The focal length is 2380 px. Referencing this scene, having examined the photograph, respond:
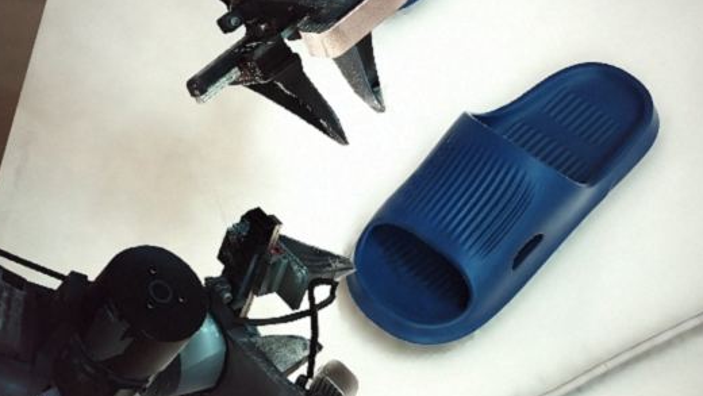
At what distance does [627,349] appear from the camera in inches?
61.00

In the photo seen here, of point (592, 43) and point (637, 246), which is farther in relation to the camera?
point (592, 43)

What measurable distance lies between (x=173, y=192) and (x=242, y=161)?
5.5 centimetres

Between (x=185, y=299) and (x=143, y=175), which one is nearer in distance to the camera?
(x=185, y=299)

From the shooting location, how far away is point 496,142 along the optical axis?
1.57 metres

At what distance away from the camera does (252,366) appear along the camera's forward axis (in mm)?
1354

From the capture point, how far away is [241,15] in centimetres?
150.9

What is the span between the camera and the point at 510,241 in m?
1.56

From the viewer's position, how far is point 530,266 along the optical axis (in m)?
1.59

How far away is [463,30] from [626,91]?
0.466 ft

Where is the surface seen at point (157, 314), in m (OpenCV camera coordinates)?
(-0.103, 0.062, 1.269)

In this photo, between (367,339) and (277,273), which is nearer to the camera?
(277,273)

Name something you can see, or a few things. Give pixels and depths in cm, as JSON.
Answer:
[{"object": "blue slipper", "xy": [448, 277], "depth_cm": 158.4}]

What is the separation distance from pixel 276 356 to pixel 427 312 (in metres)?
0.14

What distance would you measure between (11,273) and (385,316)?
0.32 meters

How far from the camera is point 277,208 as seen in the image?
1645 mm

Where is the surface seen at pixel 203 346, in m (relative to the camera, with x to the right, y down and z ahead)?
(-0.084, 0.085, 1.356)

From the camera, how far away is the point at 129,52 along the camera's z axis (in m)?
1.74
